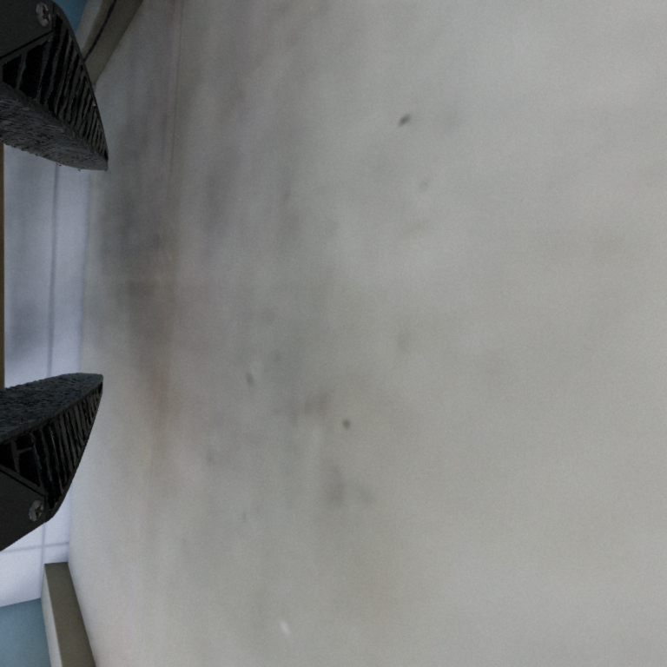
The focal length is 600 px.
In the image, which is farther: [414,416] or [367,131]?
[367,131]

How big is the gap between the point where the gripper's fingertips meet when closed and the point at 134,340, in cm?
46.7

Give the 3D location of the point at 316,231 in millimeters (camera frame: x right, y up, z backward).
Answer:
(-8, 50, -293)

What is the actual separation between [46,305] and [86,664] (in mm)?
535

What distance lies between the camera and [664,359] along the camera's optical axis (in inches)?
5.53

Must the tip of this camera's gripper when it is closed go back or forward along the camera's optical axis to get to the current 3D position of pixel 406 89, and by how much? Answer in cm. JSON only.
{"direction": "forward", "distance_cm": 4.0}

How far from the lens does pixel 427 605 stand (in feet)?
0.688

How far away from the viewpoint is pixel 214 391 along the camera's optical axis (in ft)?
1.349

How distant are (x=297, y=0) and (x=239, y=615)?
13.77 inches

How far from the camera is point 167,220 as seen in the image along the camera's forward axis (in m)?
0.542

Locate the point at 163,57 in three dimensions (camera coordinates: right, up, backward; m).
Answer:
(-0.164, 0.266, -0.580)

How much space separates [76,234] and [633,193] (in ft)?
3.225

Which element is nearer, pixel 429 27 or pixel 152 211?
pixel 429 27

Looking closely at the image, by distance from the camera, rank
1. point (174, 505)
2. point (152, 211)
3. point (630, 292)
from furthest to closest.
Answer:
1. point (152, 211)
2. point (174, 505)
3. point (630, 292)

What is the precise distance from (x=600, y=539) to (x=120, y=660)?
0.632m

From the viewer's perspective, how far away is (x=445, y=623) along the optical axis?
20.1 centimetres

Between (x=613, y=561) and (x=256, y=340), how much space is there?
23.8cm

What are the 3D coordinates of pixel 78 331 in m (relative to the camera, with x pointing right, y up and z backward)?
(-0.425, 0.004, -1.002)

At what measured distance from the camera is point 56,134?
147mm

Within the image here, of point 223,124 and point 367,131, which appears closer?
point 367,131

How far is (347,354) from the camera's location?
263 millimetres

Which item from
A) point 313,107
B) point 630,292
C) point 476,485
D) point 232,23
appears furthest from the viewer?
point 232,23

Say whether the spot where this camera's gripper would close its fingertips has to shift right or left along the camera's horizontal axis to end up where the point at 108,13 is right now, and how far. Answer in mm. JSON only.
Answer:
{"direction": "left", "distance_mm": 180}

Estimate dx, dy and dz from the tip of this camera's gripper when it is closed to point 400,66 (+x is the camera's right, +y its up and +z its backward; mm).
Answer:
(102, 86, -43)

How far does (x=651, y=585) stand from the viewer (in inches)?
5.54

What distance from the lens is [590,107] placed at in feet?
0.529

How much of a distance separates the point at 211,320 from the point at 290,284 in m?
0.126
